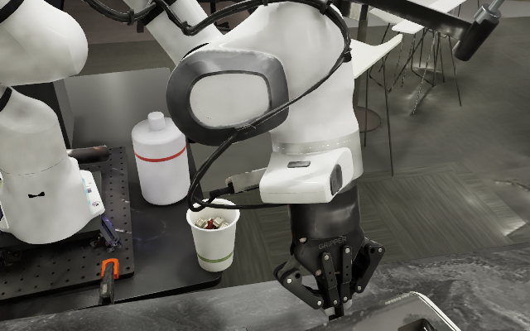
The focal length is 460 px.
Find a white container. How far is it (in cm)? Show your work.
Location: (158, 169)
Endpoints: (154, 111), (169, 204)
Size in pixels = √((169 − 154)² + (204 − 111)²) = 94 px
True size ≈ 19.9 cm
Distance from the camera = focal length × true size / size in pixels = 460 × 19.9 / 94 = 97.4 cm
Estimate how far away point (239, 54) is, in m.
0.403
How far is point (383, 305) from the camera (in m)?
0.450
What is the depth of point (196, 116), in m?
0.407
